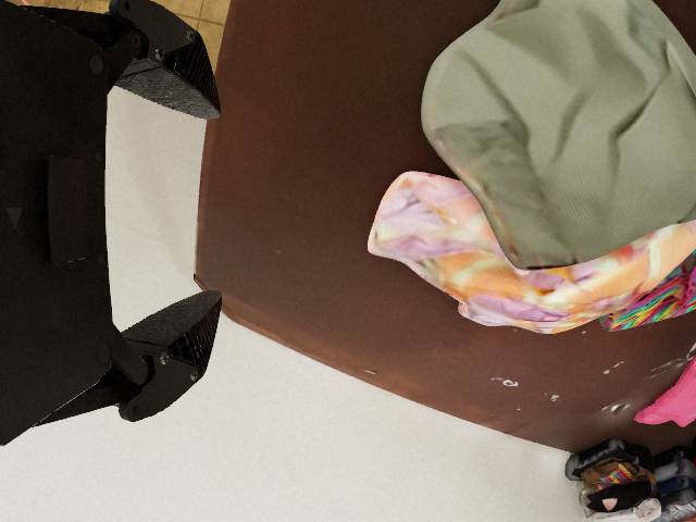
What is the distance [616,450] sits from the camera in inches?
22.14

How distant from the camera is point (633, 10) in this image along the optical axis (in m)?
0.15

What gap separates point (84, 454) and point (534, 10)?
30.32 inches

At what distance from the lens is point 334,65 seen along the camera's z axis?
1.012 feet

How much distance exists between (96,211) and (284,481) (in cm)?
56.8

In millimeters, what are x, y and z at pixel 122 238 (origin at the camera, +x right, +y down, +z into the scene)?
(-503, -50, 670)

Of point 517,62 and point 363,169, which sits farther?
point 363,169

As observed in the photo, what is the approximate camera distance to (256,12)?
286 mm

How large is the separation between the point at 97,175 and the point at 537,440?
0.90m

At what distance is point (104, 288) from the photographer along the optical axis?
6.9 cm

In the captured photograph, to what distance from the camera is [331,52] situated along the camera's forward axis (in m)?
0.30

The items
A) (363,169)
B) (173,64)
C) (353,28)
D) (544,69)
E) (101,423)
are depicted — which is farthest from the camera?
(101,423)

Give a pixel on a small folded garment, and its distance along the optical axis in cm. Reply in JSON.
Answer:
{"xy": [608, 472], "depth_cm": 56.0}

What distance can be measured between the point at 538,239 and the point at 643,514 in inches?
32.49

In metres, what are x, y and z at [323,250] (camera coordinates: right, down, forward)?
(-0.033, -0.014, 0.467)

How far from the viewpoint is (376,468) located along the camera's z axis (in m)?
0.56

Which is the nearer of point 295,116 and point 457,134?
point 457,134

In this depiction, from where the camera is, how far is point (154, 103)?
3.465 feet
